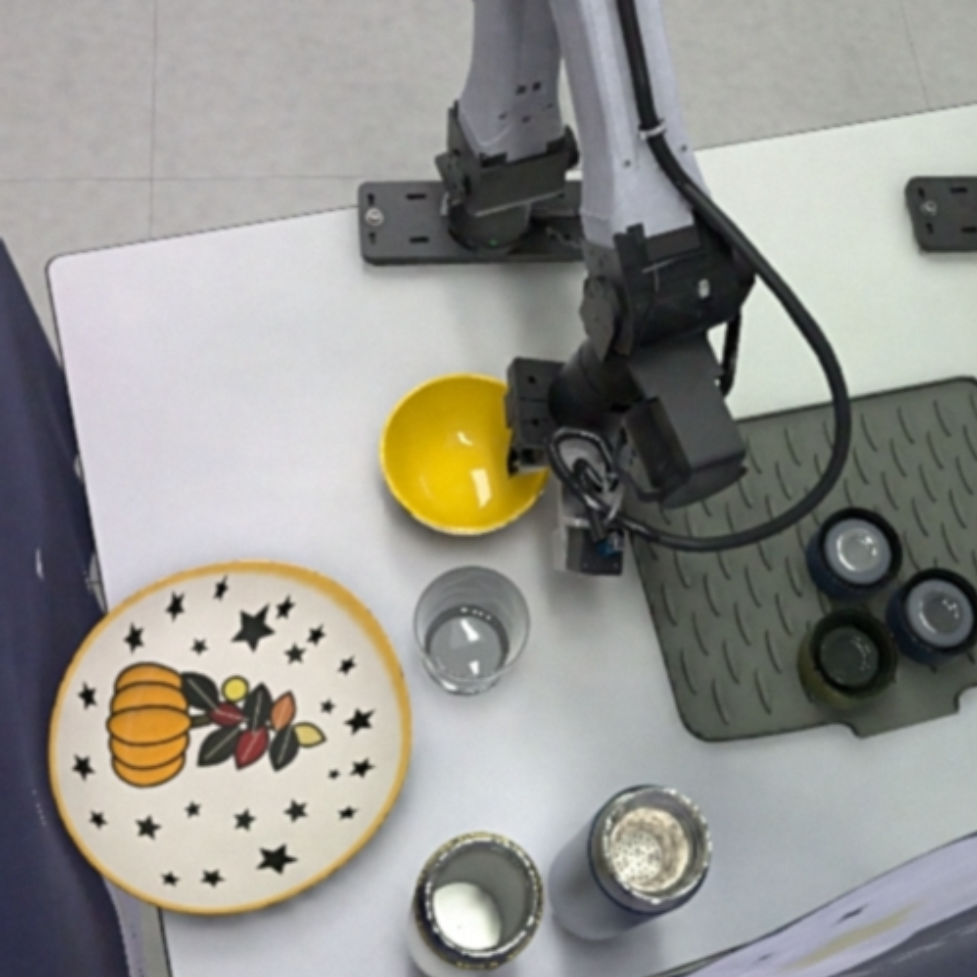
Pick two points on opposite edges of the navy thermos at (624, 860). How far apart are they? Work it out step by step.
True size ≈ 6.8 cm
Edge pixels: (586, 822), (674, 910)
Size in pixels = √((674 - 586)² + (910 - 822)²) = 124 px
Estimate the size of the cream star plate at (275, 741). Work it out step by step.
True size ≈ 22.0 cm
Edge pixels: (174, 573), (283, 900)
Size in pixels = √((283 - 174)² + (900 - 573)²) = 345 px
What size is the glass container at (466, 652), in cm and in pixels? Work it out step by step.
True size ≈ 9.0 cm
Edge pixels: (431, 682), (503, 575)
Size in pixels = √((503 - 431)² + (682 - 575)²) = 129 px
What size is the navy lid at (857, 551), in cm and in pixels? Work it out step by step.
True size ≈ 7.1 cm
Edge pixels: (820, 589), (888, 521)
Size in pixels = √((888 - 820)² + (589 - 521)²) = 96 px
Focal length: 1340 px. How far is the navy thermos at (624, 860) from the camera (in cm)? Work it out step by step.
Distance from the camera = focal length · true size / size in pixels = 1340 · 6.8 / 124 = 73.5 cm
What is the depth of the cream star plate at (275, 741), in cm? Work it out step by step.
Distance from the camera = focal length · true size / size in pixels = 1340 · 22.0 / 345 = 85.4 cm
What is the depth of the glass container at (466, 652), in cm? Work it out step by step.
Distance from the camera = focal length · true size / size in pixels = 1340 · 9.0 / 129 = 93.5 cm
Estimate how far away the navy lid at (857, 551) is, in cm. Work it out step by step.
Distance from the camera = focal length · true size / size in pixels = 1340 · 7.1 / 96 = 99.1 cm
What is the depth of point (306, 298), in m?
1.013
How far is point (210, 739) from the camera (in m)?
0.860
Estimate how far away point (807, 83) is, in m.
2.154
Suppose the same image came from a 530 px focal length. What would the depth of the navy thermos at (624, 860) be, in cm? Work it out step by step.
Distance from the camera = focal length · true size / size in pixels = 530 · 6.8 / 124 = 29.1 cm
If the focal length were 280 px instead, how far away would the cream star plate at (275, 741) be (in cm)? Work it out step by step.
Distance from the camera = focal length · true size / size in pixels = 280 · 22.0 / 345 = 17.9 cm
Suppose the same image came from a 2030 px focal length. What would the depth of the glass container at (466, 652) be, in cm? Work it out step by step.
Distance from the camera = focal length · true size / size in pixels = 2030 · 9.0 / 129 = 141.6 cm
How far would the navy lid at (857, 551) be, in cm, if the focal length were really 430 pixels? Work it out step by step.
Distance from the camera = focal length · true size / size in pixels = 430 · 7.1 / 96 = 31.8 cm
